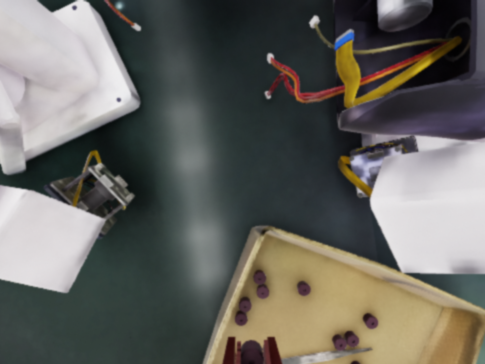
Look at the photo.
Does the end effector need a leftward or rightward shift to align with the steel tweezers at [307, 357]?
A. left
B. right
B. right
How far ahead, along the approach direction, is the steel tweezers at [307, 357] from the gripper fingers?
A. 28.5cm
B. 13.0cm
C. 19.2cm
B. 13.0cm
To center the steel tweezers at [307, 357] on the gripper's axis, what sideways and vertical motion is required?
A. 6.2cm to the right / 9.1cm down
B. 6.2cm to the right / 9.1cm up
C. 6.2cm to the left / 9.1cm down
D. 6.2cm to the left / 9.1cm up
A. 6.2cm to the right / 9.1cm down
